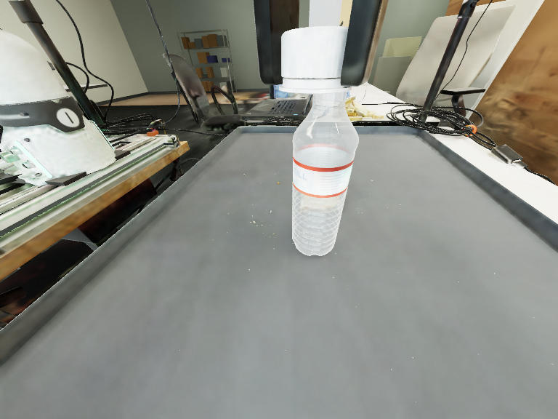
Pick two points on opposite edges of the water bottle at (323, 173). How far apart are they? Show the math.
True size ≈ 5.6 cm
Edges: (292, 173), (350, 173)
Size in the image = 350 − 292 = 58 px
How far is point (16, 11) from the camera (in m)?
0.453
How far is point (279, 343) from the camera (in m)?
0.174
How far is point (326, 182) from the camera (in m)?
0.170
